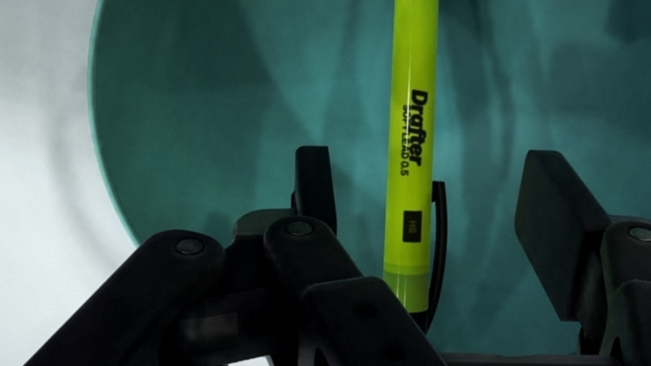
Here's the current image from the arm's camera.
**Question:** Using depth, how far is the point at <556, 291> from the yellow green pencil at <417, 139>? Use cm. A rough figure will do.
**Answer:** around 7 cm

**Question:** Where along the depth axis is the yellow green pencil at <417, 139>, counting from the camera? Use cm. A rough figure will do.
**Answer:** around 20 cm

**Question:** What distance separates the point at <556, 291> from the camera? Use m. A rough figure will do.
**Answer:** around 0.15 m

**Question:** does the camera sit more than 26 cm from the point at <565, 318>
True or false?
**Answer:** false

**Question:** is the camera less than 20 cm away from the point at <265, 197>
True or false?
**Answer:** false

